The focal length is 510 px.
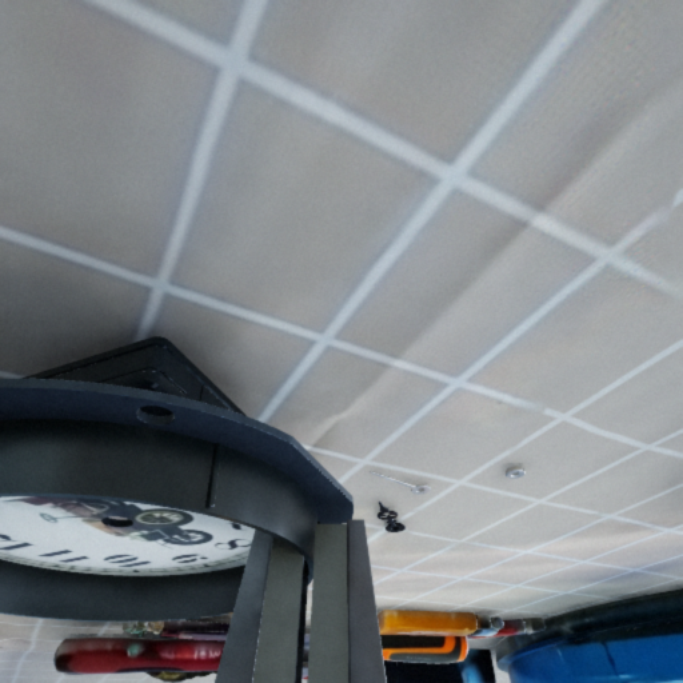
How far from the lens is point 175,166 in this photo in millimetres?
94

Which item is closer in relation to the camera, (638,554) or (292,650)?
(292,650)

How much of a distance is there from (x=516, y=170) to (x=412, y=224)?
22 millimetres

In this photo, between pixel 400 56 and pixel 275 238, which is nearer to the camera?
pixel 400 56

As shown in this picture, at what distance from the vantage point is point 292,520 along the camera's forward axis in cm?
11.2

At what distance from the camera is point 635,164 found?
9.7 centimetres

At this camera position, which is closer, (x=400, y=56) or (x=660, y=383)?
(x=400, y=56)

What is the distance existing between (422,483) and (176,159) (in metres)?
0.154

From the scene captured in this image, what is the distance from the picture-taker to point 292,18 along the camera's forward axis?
0.076 metres

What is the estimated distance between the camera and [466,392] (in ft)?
0.506

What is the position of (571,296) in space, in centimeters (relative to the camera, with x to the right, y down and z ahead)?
(5.6, -1.1, 12.4)

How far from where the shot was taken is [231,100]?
0.085 meters

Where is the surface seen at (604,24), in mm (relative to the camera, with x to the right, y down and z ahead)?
(40, -49, 78)

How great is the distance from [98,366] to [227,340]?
0.033 m

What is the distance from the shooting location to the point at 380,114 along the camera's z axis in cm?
8.8

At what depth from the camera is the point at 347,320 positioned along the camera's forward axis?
5.05 inches

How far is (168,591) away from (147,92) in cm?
15.0
